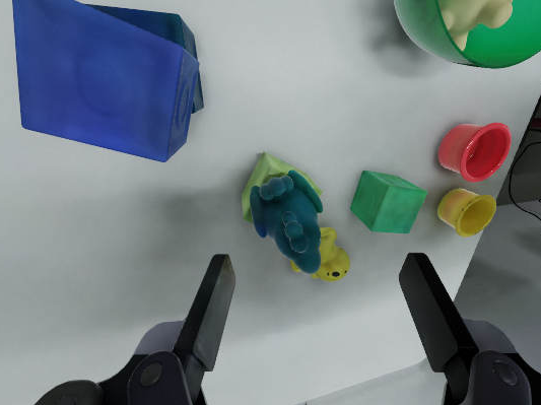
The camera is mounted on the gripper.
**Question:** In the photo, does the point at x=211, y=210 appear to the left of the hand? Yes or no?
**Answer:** Yes

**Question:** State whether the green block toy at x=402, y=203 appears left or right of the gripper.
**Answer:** Right

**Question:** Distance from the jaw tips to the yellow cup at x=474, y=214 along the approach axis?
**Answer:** Approximately 18.0 centimeters

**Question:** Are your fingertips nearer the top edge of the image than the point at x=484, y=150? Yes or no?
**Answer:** No

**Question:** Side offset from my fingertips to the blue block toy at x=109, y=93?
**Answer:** Left 9.0 centimeters

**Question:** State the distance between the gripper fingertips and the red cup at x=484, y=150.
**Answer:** Approximately 29.7 centimeters

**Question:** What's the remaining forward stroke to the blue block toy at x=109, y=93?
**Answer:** Approximately 3.1 centimeters

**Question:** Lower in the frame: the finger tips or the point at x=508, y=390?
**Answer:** The point at x=508, y=390

